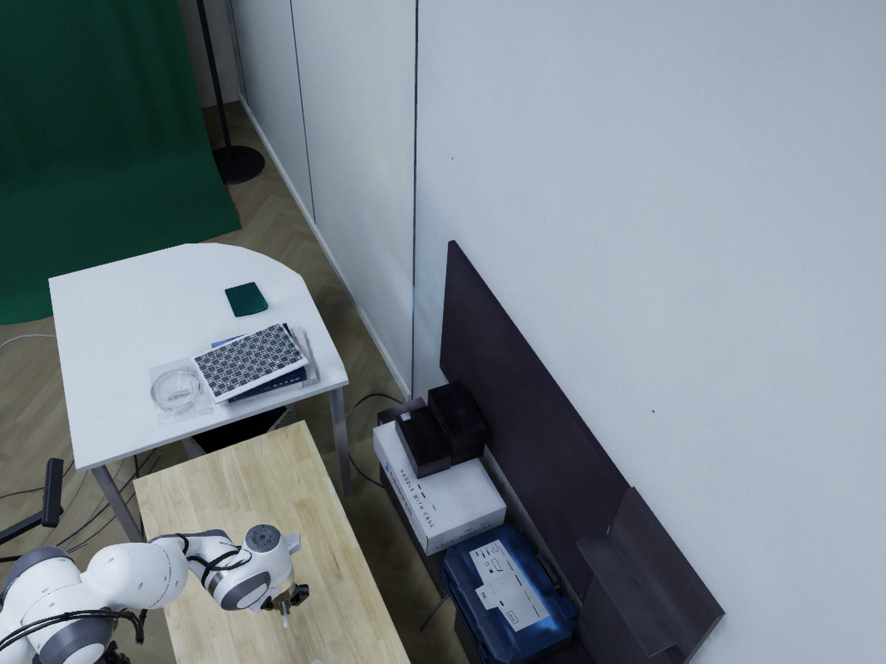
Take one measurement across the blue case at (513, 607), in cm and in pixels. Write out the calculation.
Actual size ≈ 38.4 cm
Endpoints: (477, 534), (539, 658)
Size in the image = √((539 - 477)² + (658 - 534)²) = 139 px
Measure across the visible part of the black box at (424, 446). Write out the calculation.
Actual size ≈ 21.2 cm
Endpoints: (409, 411), (436, 472)
Size in the image = √((436 - 409)² + (472 - 411)²) = 67 px
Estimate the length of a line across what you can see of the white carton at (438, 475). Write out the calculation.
Actual size ≈ 26.5 cm
Endpoints: (397, 496), (473, 458)
Size in the image = √((473 - 397)² + (496 - 458)²) = 85 px
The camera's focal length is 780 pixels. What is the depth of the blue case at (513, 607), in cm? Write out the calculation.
Distance = focal length × actual size / size in the image = 780 × 38.4 / 139 = 215.5 cm
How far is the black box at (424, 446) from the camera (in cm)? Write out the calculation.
Distance = focal length × actual size / size in the image = 780 × 21.2 / 67 = 246.8 cm
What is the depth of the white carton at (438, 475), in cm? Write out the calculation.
Distance = focal length × actual size / size in the image = 780 × 26.5 / 85 = 243.2 cm
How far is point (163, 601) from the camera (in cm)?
136.2
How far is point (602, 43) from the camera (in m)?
1.352
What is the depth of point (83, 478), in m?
3.003
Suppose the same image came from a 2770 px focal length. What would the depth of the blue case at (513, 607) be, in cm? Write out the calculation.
Distance = focal length × actual size / size in the image = 2770 × 38.4 / 139 = 765.2 cm
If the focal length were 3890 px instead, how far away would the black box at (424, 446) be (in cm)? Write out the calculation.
Distance = focal length × actual size / size in the image = 3890 × 21.2 / 67 = 1230.9 cm
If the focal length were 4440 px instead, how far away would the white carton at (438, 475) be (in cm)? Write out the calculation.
Distance = focal length × actual size / size in the image = 4440 × 26.5 / 85 = 1384.2 cm
